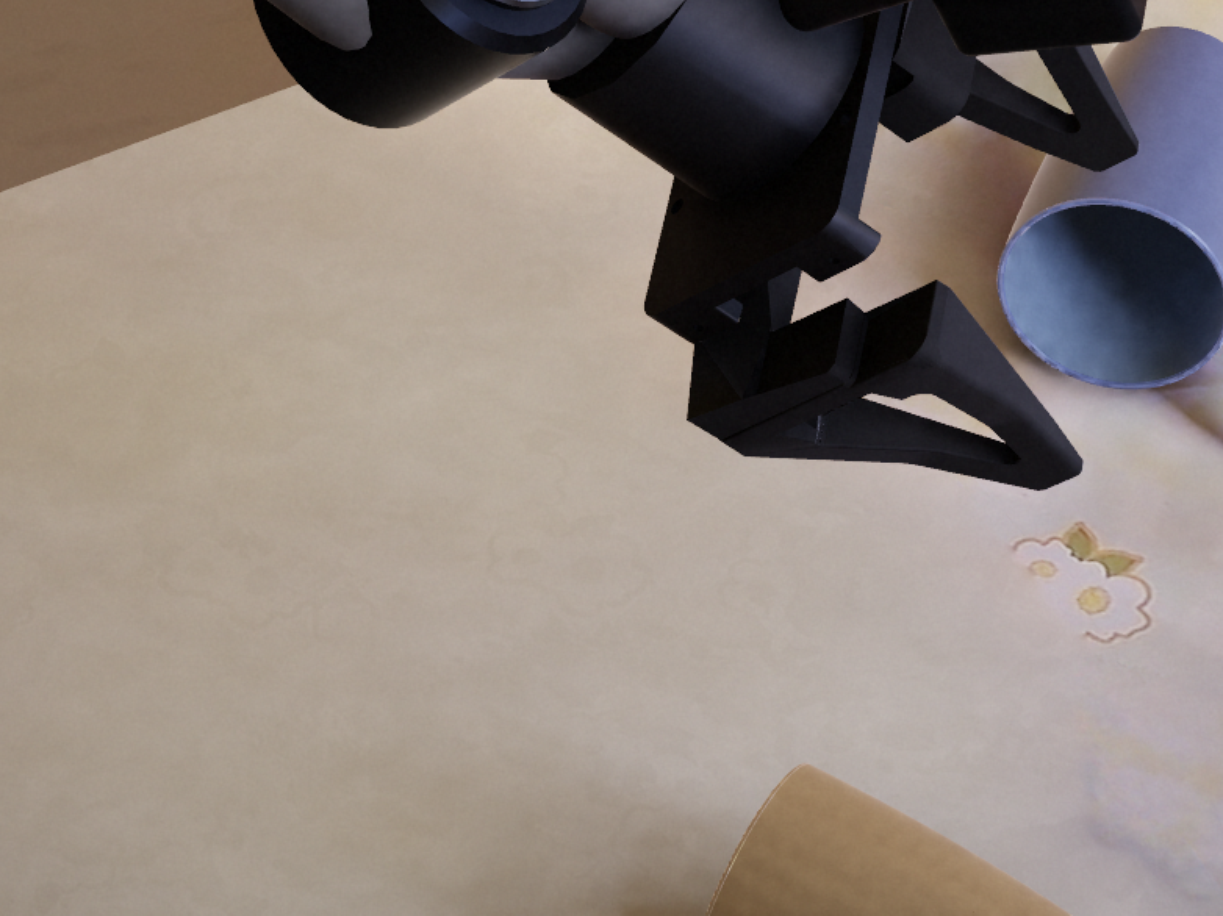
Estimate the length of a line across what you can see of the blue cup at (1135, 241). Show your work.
True span: about 11.8 cm
Edge pixels: (1079, 379), (1219, 39)
Span in the image = sqrt((1219 - 1079)^2 + (379 - 39)^2) = 368 px
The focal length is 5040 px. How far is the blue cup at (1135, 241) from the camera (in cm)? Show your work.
Distance from the camera = focal length * true span / span in the image = 5040 * 11.8 / 368 = 161.6 cm
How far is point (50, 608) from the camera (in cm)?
144.5
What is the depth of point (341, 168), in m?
1.576
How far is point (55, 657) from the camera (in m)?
1.432
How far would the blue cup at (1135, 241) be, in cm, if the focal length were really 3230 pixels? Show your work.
Distance from the camera = focal length * true span / span in the image = 3230 * 11.8 / 368 = 103.6 cm
